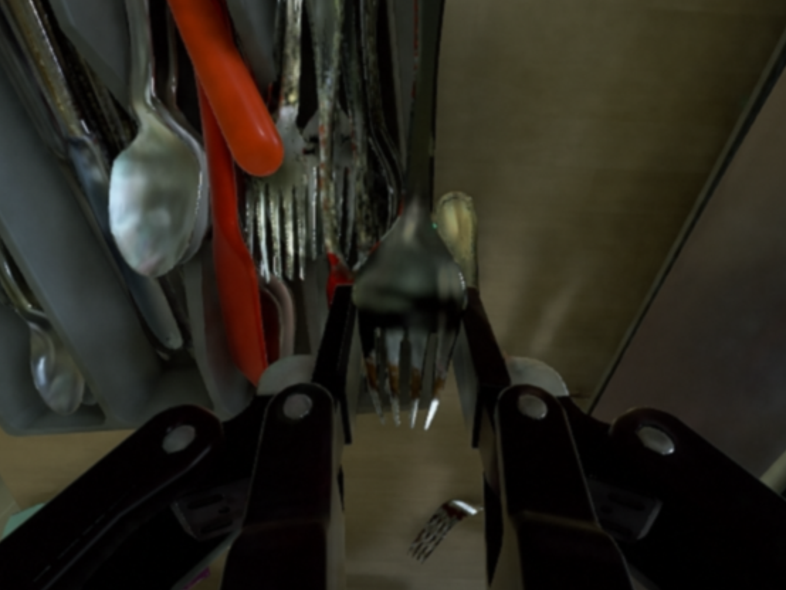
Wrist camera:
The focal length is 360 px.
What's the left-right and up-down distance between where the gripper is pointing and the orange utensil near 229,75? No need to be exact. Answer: The move is 3 inches to the left and 2 inches up.
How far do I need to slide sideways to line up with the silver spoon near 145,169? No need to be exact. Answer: Should be 5 inches to the left.
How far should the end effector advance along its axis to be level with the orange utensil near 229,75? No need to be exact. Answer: 3 inches ahead.
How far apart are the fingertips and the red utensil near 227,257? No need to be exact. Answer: It's 4 inches.
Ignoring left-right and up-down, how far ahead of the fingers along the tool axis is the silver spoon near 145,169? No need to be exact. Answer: Around 3 inches forward.
